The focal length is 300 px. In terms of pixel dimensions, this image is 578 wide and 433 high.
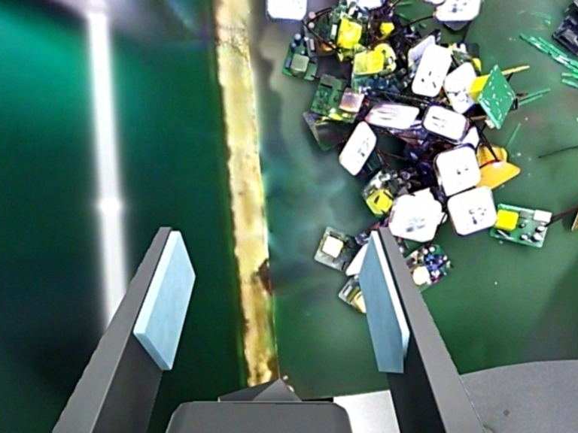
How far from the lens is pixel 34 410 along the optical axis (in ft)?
1.053

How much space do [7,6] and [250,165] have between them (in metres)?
0.351

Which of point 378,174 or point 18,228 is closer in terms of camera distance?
point 378,174

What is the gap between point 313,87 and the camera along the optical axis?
0.345 m

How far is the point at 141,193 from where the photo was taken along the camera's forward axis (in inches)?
13.30

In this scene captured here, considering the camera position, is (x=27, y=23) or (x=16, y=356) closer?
(x=16, y=356)

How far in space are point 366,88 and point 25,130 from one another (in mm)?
388

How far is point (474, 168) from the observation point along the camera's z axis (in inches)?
10.56

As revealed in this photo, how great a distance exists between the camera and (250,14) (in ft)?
1.141

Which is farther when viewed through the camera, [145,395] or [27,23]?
[27,23]

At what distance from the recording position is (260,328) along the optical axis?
32.8 cm

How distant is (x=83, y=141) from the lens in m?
0.340

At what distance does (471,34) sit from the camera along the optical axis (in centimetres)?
35.3

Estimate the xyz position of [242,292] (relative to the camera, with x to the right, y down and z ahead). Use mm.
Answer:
(-53, 85, 331)

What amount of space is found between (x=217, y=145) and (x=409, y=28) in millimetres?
260

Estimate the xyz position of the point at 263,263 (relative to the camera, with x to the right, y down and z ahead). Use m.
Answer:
(-0.030, 0.053, 0.333)

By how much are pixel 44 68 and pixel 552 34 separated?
60.1cm
